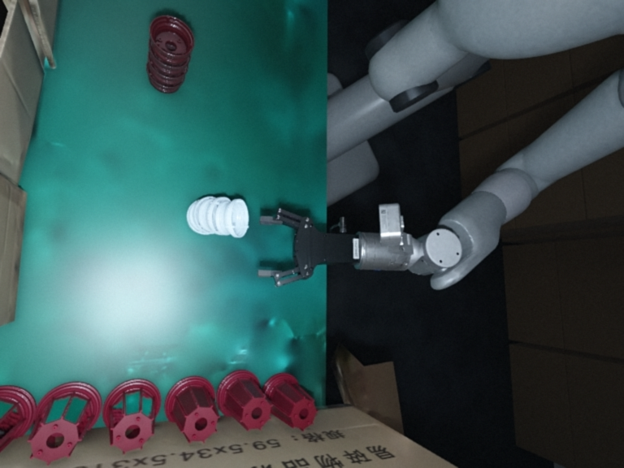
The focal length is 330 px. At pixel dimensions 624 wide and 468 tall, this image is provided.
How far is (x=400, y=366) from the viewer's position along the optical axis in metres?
1.68

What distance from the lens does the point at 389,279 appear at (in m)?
1.71

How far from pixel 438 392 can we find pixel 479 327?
1.579ft

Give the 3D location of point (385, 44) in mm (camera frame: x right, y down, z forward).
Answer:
(147, -380, 667)

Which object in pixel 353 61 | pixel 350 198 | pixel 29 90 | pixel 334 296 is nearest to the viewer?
pixel 29 90

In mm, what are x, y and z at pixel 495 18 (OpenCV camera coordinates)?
(254, -299, 461)

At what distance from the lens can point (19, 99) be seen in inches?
16.10

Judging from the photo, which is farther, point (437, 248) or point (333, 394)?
point (333, 394)

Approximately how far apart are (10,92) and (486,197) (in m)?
0.68

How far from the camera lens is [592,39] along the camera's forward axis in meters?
0.44

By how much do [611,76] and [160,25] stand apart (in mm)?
648

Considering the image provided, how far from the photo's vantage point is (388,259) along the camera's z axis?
1.612ft

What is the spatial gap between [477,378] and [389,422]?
57.92 inches

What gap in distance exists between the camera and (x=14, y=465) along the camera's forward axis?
1.215 ft

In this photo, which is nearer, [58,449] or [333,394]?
[58,449]

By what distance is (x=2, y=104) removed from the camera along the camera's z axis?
360 mm

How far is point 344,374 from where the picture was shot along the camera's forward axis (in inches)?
28.03
